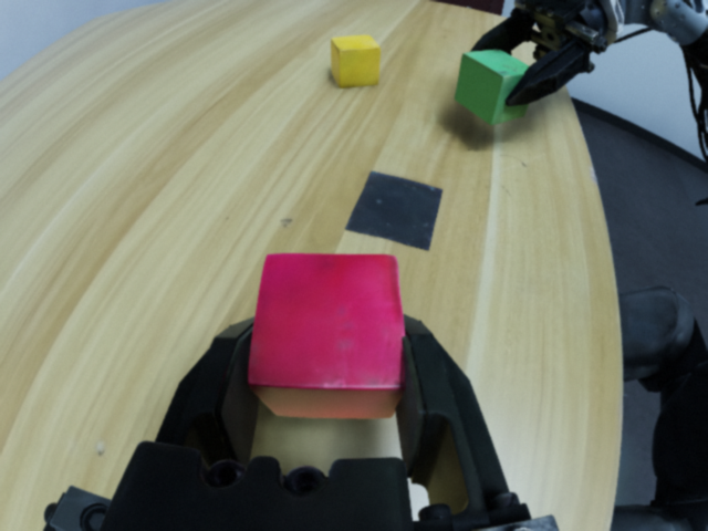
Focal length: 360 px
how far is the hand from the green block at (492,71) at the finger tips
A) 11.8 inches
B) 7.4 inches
B
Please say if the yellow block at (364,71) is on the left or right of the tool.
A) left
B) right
B
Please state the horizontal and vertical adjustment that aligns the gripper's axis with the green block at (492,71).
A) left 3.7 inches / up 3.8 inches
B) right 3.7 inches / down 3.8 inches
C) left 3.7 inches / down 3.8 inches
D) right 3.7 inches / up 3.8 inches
D
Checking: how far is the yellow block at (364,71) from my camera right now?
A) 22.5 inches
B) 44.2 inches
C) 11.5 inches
C
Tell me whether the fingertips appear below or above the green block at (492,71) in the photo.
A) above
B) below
B
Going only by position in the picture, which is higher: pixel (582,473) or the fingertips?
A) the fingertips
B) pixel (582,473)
A
